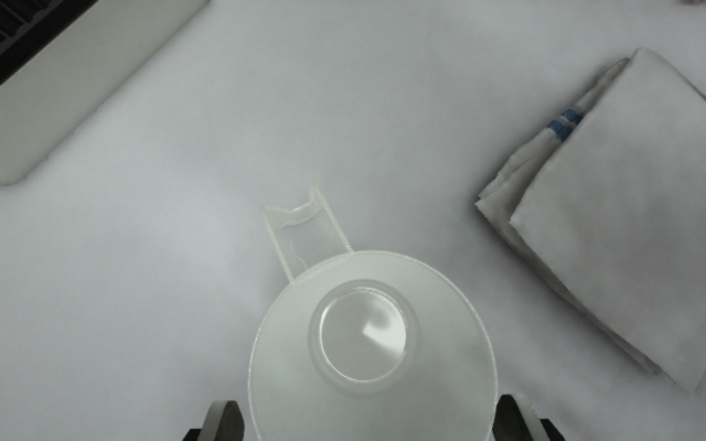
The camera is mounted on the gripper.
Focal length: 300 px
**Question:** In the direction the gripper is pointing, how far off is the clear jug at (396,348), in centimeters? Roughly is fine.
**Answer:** 5 centimetres

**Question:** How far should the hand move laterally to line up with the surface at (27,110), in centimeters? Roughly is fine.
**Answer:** 20 centimetres to the left

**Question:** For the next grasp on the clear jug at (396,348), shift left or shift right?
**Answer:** Right

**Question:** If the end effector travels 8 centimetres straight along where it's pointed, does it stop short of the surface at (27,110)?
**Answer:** Yes

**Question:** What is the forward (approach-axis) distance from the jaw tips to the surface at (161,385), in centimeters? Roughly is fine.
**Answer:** 3 centimetres

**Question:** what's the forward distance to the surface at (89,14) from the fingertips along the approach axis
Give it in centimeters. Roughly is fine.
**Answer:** 15 centimetres

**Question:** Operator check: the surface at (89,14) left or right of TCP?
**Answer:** Left

